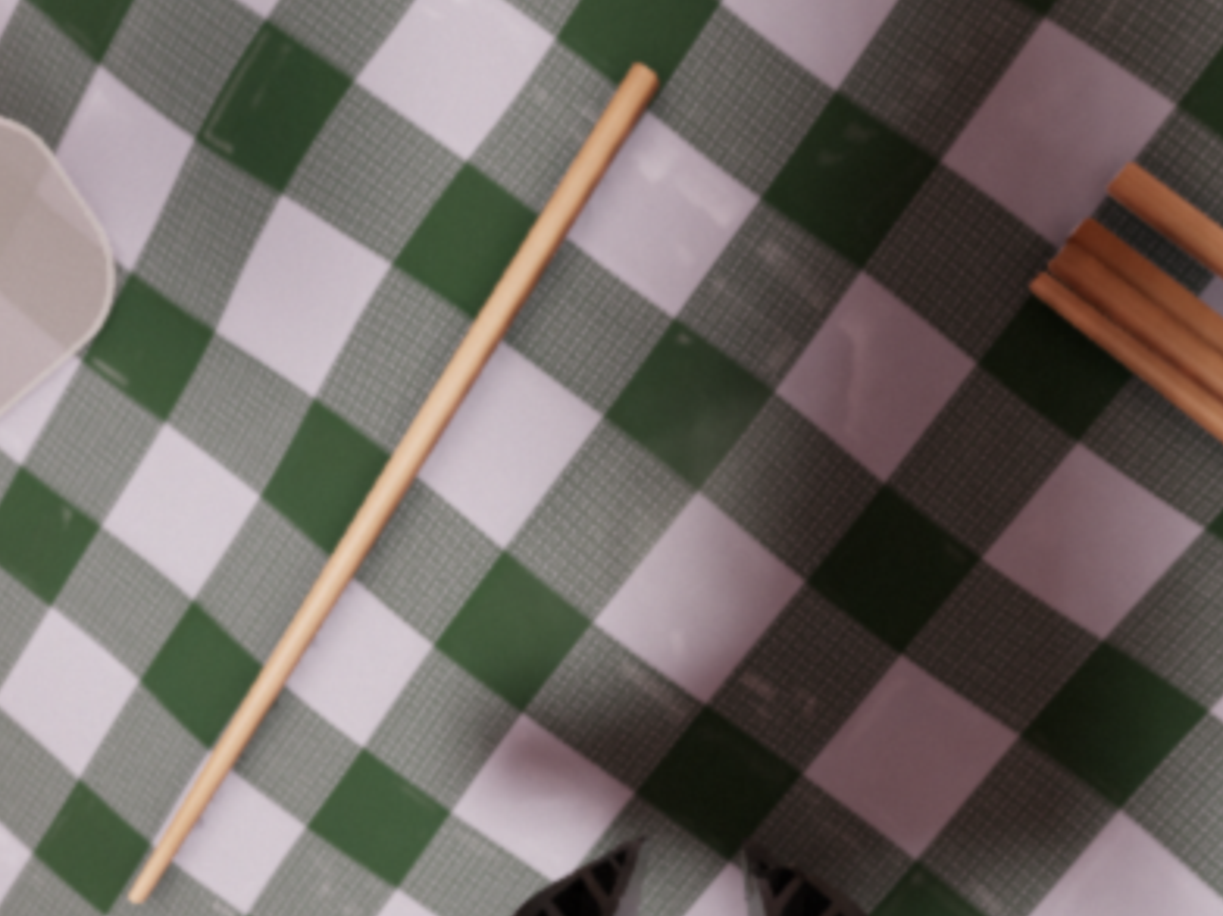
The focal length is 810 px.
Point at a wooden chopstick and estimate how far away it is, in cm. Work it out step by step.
Location: (192, 808)
Endpoints: (131, 903), (650, 69)
Size in the image = √((650 − 131)² + (903 − 69)²) = 982 px
Real size ≈ 24.0 cm
Distance = focal length × real size / size in the image = 810 × 24.0 / 982 = 19.8 cm
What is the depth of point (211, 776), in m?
0.202
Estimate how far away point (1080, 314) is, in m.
0.164
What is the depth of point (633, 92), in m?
0.171
